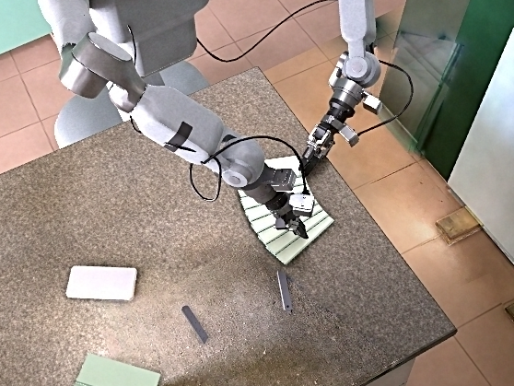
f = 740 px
> How long is the wooden support block near column 462, row 226 in actual size (metres)? Leave out the unit.
0.14
> How far should the jaws open to grab the wooden support block near column 462, row 226 (metres)? Leave out the unit.
0.09
